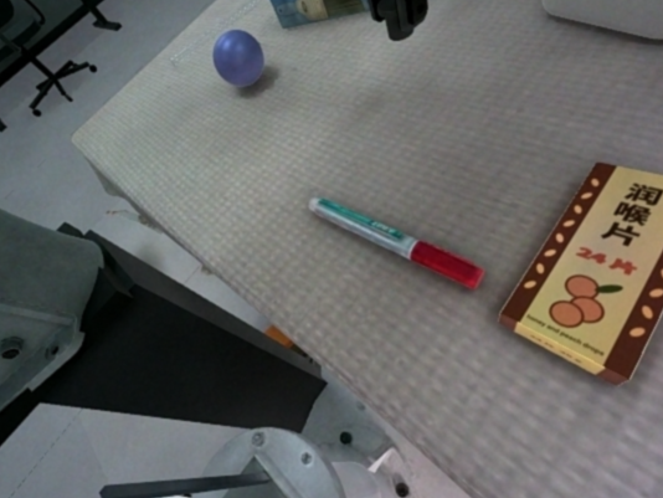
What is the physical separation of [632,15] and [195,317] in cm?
50.5

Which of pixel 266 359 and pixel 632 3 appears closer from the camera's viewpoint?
pixel 632 3

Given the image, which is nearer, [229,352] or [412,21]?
[412,21]

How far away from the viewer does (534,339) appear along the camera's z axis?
0.200 metres

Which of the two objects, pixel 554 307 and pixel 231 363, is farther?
pixel 231 363

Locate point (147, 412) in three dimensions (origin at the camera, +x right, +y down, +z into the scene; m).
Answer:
(-0.236, 0.209, 0.432)

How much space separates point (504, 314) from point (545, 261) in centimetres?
4.1

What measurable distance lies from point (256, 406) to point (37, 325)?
1.376 ft

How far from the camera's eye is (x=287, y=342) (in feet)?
3.188

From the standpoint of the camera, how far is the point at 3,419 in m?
0.288

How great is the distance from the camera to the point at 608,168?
0.729 feet

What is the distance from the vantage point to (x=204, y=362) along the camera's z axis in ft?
1.545

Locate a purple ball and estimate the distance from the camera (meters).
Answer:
(235, 63), 0.407 meters

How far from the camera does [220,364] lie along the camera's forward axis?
499mm

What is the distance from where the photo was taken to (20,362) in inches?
11.81

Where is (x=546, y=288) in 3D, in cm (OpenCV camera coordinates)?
(12.1, 2.2, 20.0)

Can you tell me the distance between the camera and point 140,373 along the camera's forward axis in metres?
0.397
